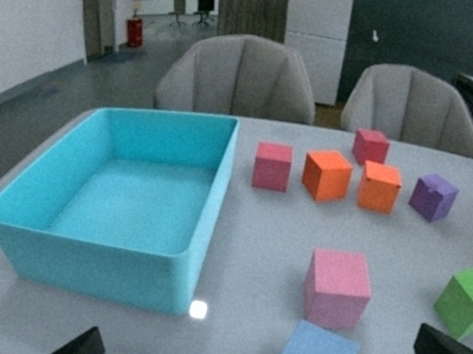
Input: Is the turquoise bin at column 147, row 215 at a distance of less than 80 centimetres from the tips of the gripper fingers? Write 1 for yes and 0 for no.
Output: 1
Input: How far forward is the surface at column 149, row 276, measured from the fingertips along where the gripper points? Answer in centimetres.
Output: About 18.8 centimetres.
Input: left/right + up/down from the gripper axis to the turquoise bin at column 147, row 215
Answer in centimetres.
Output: It's 14.7 centimetres left and 9.8 centimetres down.
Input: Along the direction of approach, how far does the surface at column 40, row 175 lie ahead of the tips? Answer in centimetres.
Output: Something like 32.2 centimetres.
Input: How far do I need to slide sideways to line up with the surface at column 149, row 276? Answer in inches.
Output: For the surface at column 149, row 276: 3.7 inches left.
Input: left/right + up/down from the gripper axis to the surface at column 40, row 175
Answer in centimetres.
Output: Go 28.8 centimetres left and 2.2 centimetres down.
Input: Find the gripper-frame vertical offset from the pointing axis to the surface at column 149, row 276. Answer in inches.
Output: It's 3.6 inches down in the gripper's frame.
